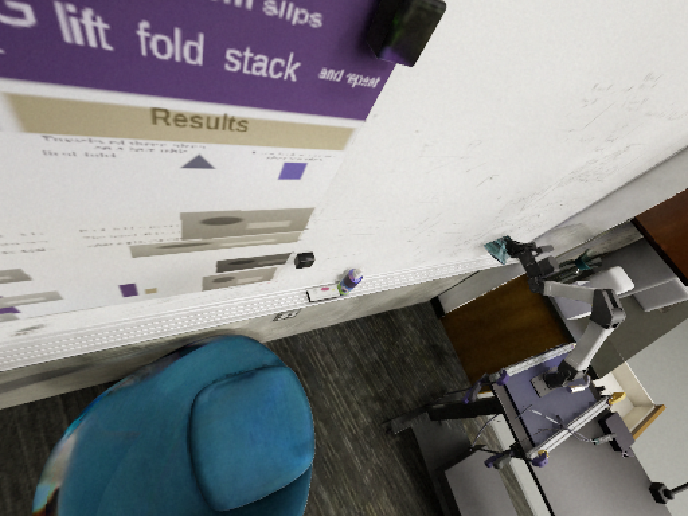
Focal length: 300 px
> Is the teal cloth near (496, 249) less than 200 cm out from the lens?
Yes
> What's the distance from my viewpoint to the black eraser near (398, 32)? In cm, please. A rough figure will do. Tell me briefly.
Roughly 34 cm.
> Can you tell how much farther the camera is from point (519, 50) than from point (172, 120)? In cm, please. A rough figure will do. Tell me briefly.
By about 9 cm.
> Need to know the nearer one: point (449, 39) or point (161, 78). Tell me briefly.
point (161, 78)
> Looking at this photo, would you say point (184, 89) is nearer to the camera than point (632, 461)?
Yes
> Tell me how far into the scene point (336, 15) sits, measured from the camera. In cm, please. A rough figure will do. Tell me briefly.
It's 35 cm away.
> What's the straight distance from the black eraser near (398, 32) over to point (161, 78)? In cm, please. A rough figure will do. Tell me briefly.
About 27 cm apart.
